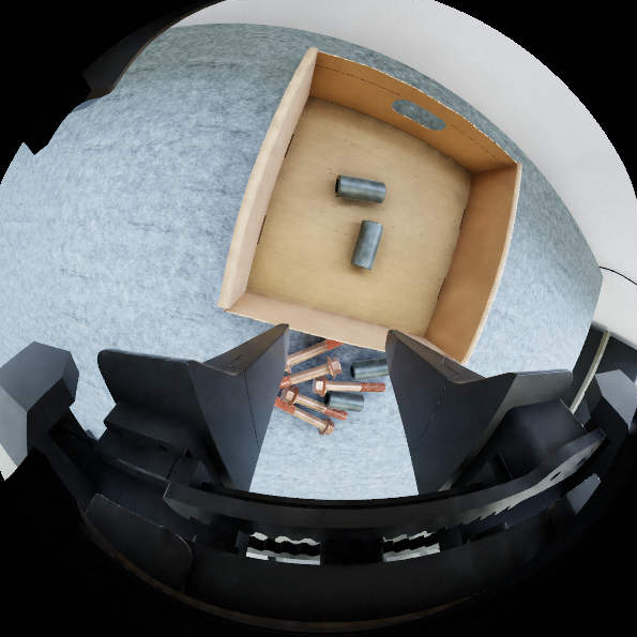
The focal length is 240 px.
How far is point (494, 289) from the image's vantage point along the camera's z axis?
0.144 m

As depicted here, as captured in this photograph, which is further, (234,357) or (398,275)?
(398,275)

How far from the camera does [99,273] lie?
0.525 feet

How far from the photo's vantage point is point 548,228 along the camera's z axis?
205 millimetres

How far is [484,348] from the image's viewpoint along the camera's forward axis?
0.242 m

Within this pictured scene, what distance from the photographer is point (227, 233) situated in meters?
0.172

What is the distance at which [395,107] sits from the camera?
0.495ft

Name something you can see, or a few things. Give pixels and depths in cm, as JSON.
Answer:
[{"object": "dark grey sleeve", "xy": [365, 374], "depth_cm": 20.5}, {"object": "copper bolt", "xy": [330, 368], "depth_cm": 19.7}]

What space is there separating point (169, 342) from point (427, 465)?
0.218 meters

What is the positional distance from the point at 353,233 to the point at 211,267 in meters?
0.118

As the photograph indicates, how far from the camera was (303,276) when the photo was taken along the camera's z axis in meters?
0.188

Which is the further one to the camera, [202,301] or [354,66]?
[202,301]

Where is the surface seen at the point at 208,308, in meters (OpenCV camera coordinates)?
(-0.093, -0.009, 0.188)

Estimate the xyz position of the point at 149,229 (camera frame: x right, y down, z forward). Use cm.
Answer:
(-14.3, -7.7, 15.9)

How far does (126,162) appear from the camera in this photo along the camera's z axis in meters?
0.134

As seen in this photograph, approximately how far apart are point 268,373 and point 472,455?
0.221 ft

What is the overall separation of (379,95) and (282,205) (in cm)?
11.7

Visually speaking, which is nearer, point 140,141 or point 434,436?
point 434,436
